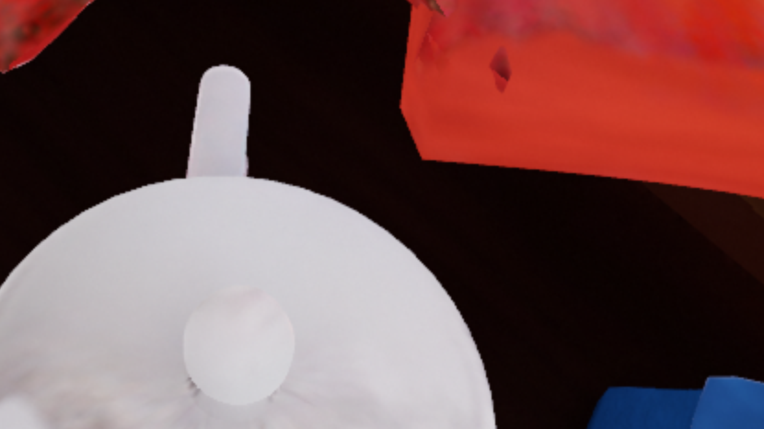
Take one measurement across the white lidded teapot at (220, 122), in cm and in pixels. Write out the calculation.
Actual size ≈ 1.1 cm
Edge pixels: (195, 122), (248, 123)
Apparent size = √((248 − 195)² + (123 − 122)²) = 53 px
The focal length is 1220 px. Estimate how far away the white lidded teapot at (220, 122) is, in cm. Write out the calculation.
Distance from the camera = focal length × actual size / apparent size = 1220 × 1.1 / 53 = 25.3 cm
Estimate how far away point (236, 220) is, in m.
0.22
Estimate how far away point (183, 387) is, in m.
0.19
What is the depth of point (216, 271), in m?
0.21
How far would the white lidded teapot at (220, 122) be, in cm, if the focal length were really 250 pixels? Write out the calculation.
Distance from the camera = focal length × actual size / apparent size = 250 × 1.1 / 53 = 5.2 cm
